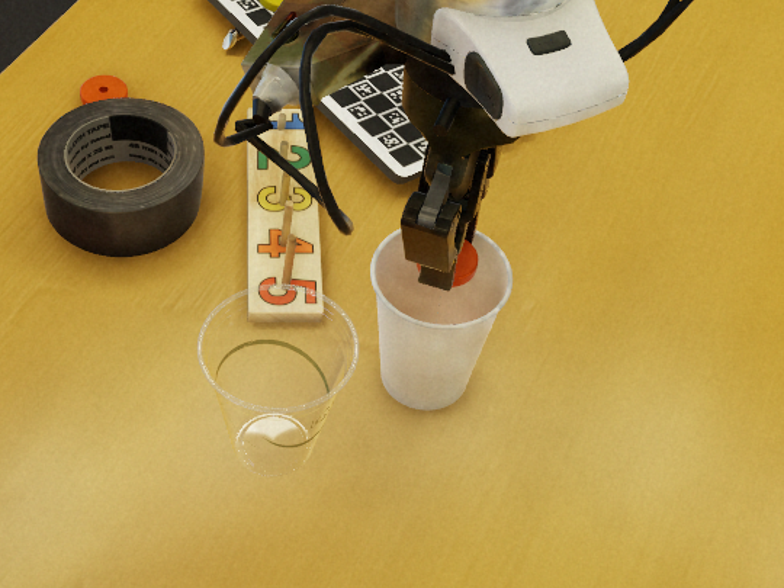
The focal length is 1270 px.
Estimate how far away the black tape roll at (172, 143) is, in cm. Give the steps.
Physical span ≈ 11.5 cm
Opposite edges: (39, 177), (202, 177)
Apparent span = 202 - 39 = 163 px
Depth = focal length · physical span / apparent span = 1270 · 11.5 / 163 = 89.6 cm
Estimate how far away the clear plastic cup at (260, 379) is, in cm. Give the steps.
Physical span ≈ 10.5 cm
Opposite edges: (230, 438), (309, 289)
Apparent span = √((309 - 230)² + (438 - 289)²) = 169 px
Depth = focal length · physical span / apparent span = 1270 · 10.5 / 169 = 78.9 cm
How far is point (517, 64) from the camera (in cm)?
57.9
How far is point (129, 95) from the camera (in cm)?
103.4
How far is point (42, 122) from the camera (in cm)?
100.6
